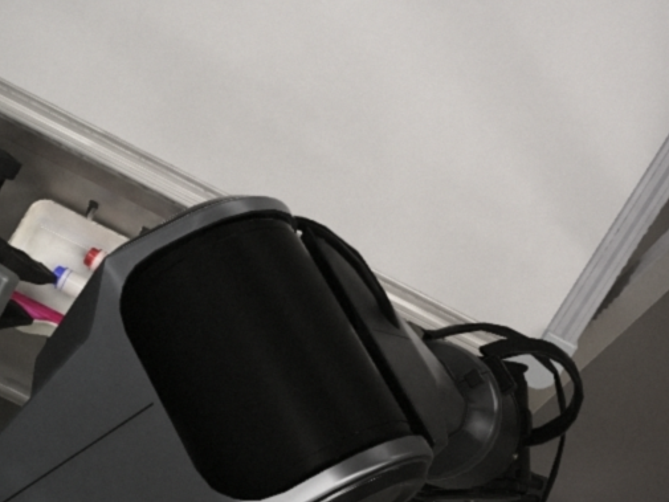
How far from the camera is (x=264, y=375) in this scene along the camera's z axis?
1.114 ft

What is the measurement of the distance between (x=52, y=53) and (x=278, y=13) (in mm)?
136

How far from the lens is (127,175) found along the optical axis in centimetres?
75.3

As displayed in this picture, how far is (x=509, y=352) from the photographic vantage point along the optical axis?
0.53 metres

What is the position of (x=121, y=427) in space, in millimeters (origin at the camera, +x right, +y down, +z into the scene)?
(-57, 47, 339)

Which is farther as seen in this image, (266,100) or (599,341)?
(599,341)

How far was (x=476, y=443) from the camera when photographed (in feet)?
1.65

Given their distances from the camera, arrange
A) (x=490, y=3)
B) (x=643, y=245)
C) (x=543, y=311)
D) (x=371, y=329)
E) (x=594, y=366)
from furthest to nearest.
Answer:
(x=594, y=366) → (x=643, y=245) → (x=543, y=311) → (x=490, y=3) → (x=371, y=329)

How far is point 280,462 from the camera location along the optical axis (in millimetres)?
332

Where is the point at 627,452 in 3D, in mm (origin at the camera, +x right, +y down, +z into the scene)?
(332, 228, 1442)

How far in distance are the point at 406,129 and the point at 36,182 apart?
284mm

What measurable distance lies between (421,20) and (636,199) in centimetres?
16.0

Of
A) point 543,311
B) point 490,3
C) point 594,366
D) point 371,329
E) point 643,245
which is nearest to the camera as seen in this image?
point 371,329

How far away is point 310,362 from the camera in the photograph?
34.3 centimetres

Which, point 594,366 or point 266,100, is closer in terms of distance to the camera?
point 266,100

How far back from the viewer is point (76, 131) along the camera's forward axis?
750mm

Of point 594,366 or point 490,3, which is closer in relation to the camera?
point 490,3

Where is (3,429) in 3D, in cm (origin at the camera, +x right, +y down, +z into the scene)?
(-9.1, 4.9, 35.0)

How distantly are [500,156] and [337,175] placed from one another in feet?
0.31

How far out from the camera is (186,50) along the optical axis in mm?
728

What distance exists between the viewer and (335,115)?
731 mm

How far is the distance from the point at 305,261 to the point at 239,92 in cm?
38.1

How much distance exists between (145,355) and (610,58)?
1.382ft
